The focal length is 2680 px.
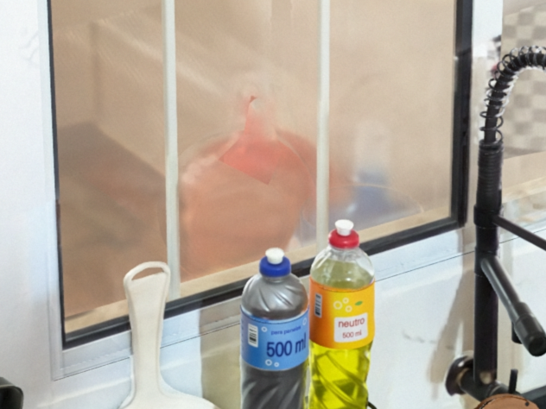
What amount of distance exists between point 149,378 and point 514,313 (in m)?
0.366

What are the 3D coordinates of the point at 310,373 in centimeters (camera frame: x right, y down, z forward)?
(3.7, 16.5, 262.7)

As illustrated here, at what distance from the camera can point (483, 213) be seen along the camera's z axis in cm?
273.9

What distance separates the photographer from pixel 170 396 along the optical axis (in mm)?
2637

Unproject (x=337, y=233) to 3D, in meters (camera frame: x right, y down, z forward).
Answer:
(0.061, 0.028, 2.562)

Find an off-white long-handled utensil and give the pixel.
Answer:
(148,315)

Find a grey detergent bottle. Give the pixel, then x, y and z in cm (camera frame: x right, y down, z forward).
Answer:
(282, 380), at (0.9, 16.8, 256.5)

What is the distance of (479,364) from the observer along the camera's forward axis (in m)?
2.819

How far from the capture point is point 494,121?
2.699m

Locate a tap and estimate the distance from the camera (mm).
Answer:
[479, 380], 2828 mm

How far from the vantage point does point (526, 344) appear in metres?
2.614

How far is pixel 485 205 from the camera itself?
2.737 m

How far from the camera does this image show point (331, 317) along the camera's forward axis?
8.438 ft

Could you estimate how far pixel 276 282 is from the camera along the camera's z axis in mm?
2535
